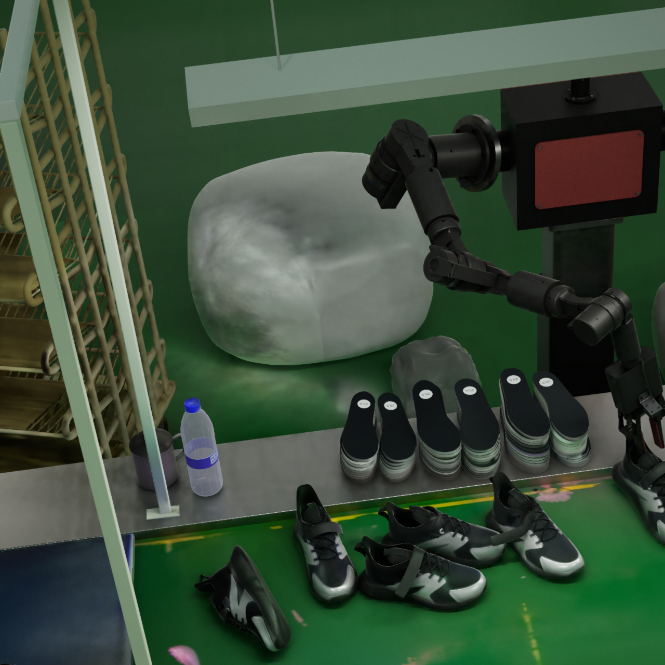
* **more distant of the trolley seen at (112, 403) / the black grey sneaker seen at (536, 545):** trolley
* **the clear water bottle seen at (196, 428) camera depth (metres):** 2.81
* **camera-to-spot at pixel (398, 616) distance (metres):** 2.65
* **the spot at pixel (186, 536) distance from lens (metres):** 2.86
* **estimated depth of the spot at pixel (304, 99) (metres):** 1.95
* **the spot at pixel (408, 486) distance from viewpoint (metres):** 2.89
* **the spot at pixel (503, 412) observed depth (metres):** 2.98
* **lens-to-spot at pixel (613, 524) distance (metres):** 2.79
